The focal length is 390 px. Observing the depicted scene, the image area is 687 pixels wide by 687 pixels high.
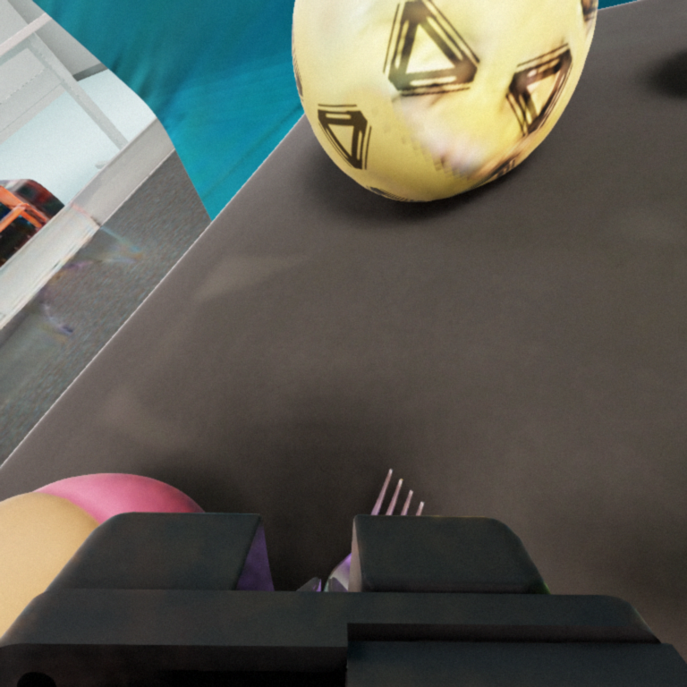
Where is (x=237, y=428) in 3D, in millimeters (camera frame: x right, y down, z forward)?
(-61, 49, 223)

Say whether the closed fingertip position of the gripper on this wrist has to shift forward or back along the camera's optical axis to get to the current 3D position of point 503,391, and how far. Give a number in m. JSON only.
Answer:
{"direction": "forward", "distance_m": 0.032}

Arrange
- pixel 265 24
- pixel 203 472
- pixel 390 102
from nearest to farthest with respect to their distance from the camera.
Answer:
1. pixel 390 102
2. pixel 203 472
3. pixel 265 24

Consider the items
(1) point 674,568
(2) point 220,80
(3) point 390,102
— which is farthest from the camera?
(2) point 220,80

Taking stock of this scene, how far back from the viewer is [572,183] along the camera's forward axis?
0.223 metres

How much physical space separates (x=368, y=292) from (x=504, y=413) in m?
0.110

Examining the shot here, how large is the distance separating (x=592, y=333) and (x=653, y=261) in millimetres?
47

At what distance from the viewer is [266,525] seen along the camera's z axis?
18.3 centimetres

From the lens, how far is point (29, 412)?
1391 millimetres

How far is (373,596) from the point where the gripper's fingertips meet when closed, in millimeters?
124

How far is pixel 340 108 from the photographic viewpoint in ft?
0.642

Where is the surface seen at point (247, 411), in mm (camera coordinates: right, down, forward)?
(-56, 40, 227)

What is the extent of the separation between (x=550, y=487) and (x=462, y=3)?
192 mm

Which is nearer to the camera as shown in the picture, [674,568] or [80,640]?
[80,640]

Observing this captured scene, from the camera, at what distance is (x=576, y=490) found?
5.59 inches

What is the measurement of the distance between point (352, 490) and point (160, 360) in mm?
189

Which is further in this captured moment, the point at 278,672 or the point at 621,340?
the point at 621,340

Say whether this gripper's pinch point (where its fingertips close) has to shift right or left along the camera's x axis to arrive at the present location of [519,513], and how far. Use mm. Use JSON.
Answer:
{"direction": "right", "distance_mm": 73}

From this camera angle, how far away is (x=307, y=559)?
167mm

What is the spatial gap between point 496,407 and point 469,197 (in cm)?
14.8

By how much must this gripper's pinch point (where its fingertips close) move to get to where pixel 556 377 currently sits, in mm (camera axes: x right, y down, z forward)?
(99, -75, 26)

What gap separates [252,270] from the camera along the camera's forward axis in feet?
1.002

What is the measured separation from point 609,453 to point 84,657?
0.165 m

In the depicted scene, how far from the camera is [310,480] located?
187 millimetres

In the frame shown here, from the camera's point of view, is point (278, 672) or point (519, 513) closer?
point (278, 672)

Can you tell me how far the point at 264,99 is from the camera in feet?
1.940

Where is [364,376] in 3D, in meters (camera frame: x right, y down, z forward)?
(0.011, 0.017, 0.207)
